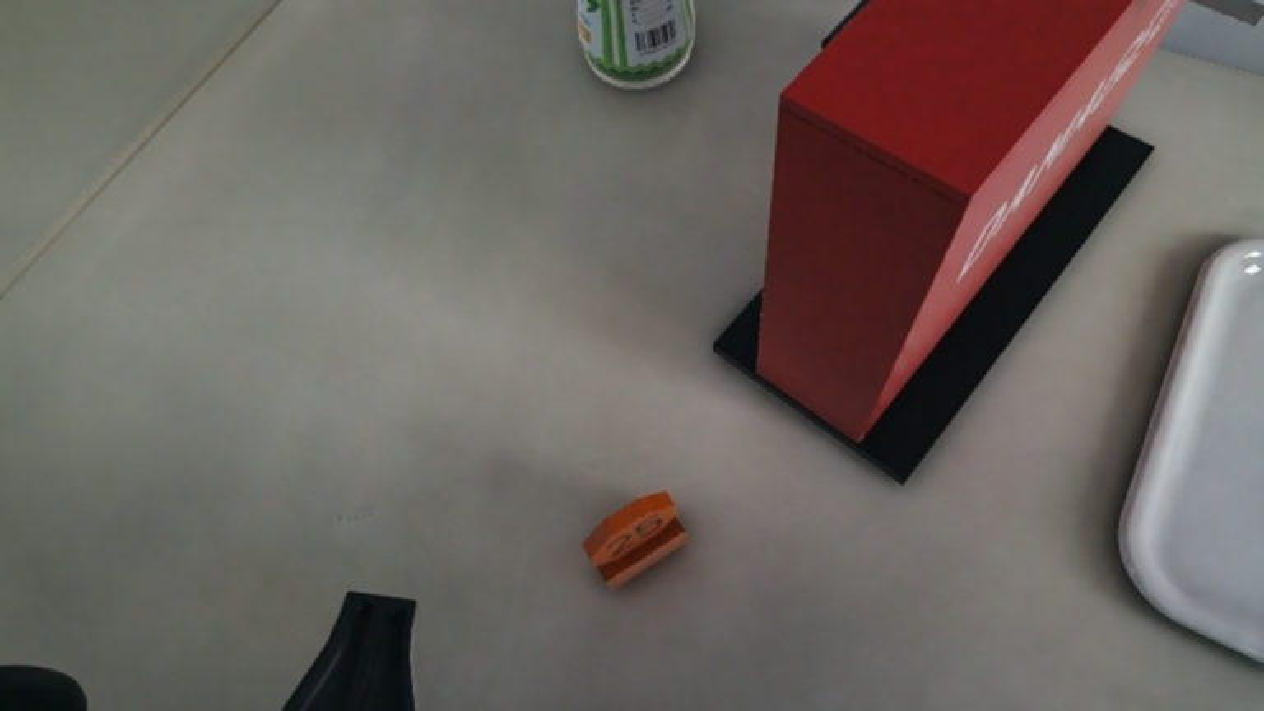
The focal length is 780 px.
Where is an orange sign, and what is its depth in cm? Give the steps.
Location: (642, 545)
Edges: (594, 564), (676, 511)
Size in the image = sqrt((676 - 594)**2 + (564 - 511)**2) = 98 px
True size ~ 4.0 cm
Distance from the camera = focal length * true size / size in the image = 780 * 4.0 / 98 = 31.8 cm
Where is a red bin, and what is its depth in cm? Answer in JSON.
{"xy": [907, 305], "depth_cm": 24.7}
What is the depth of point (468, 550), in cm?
36.5
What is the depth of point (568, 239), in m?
0.434
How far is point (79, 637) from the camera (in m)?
0.367
